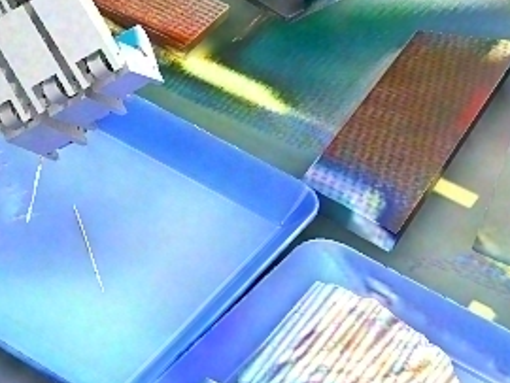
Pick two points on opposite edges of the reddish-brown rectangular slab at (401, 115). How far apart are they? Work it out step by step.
True span ≈ 9.0 cm
Endpoints: (368, 93), (457, 152)
Apparent span = √((457 − 368)² + (152 − 93)²) = 107 px
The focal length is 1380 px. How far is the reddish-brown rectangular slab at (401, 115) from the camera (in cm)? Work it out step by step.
Distance = focal length × true span / apparent span = 1380 × 9.0 / 107 = 116.1 cm
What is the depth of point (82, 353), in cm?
88.2
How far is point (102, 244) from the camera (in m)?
0.967
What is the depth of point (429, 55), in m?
1.204
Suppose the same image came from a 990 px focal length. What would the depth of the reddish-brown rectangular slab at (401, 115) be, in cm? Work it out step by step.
Distance = focal length × true span / apparent span = 990 × 9.0 / 107 = 83.3 cm
